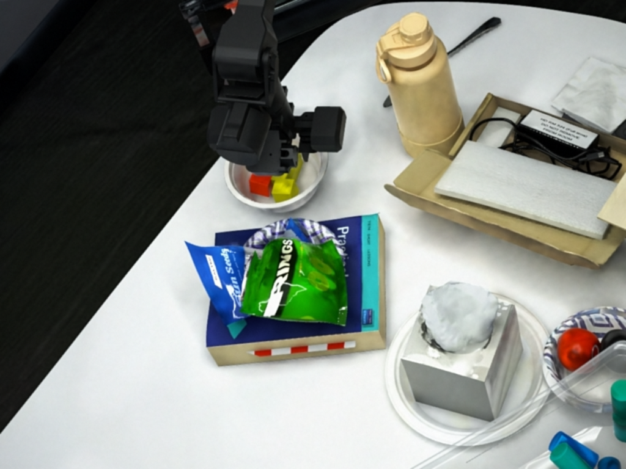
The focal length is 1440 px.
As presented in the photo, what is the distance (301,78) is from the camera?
223.3cm

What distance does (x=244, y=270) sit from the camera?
194.6cm

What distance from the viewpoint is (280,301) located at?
187.9cm

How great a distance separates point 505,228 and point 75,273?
4.766 ft

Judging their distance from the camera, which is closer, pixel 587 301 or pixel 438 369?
pixel 438 369

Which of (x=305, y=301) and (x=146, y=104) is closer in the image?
(x=305, y=301)

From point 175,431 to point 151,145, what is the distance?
1367mm

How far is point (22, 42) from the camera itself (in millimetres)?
3352

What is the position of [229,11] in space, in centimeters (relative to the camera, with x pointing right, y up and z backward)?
(-13.5, 36.1, -233.3)

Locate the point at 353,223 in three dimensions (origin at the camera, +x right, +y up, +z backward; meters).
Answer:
(0.057, 0.016, -2.016)

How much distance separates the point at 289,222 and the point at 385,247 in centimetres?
14.6

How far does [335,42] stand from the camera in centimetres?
225.6

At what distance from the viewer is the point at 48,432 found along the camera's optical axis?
200.3cm

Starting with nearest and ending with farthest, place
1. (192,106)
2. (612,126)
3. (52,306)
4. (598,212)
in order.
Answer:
(598,212)
(612,126)
(52,306)
(192,106)

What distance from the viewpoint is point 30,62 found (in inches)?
133.63

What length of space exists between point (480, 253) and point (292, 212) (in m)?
0.29

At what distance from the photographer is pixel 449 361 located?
1.78 meters
